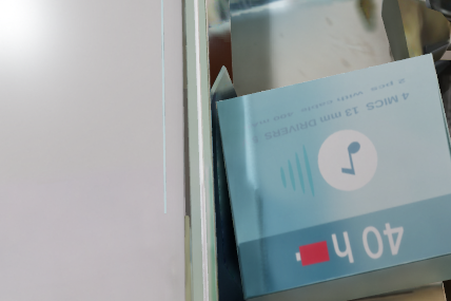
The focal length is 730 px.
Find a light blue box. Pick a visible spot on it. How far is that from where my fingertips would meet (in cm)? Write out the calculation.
Where the fingertips would meet: pixel (277, 216), depth ≈ 11.2 cm
Light blue box: pixel (387, 174), depth ≈ 31.2 cm
Ahead = object depth − fingertip depth = 31.2 − 11.2 = 20.0 cm
Right of the fingertips ≈ 6.6 cm
Down from the fingertips ≈ -2.5 cm
Total distance = √(ahead² + right² + down²) = √(20.0² + 6.6² + (-2.5)²) = 21.2 cm
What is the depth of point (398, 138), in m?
0.31
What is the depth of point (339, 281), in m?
0.31
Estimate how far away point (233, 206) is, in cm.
33.2
